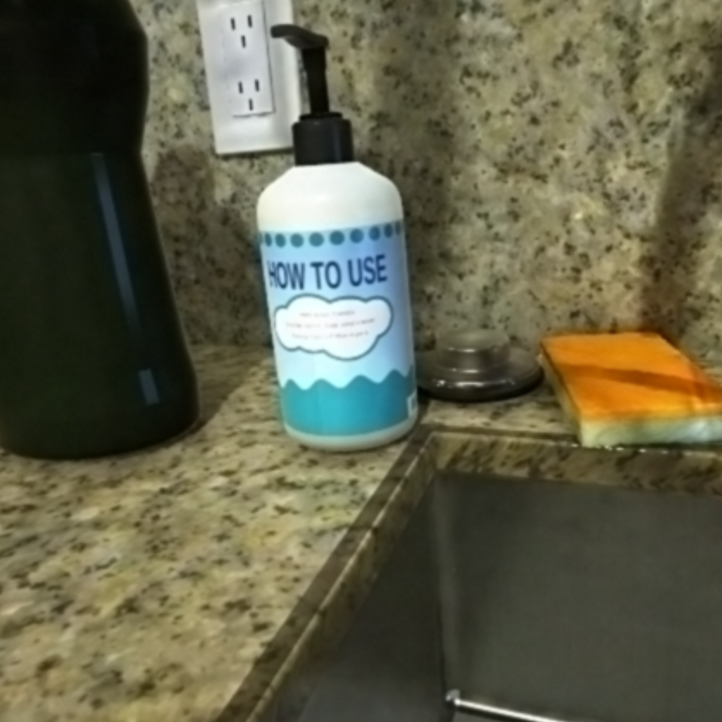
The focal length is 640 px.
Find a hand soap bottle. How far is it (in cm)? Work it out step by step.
Pixel: (324, 257)
Endpoints: (313, 32), (351, 451)
Span in pixels = sqrt((351 - 313)^2 + (451 - 32)^2) = 421 px
Physical span ≈ 18.3 cm
Distance from the camera = focal length * physical span / span in pixels = 640 * 18.3 / 421 = 27.8 cm
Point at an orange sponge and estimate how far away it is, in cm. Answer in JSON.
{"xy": [598, 400], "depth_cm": 28.8}
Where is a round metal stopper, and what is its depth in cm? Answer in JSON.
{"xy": [454, 362], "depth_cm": 35.9}
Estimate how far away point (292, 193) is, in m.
0.27
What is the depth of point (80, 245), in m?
0.29
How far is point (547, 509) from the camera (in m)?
0.30
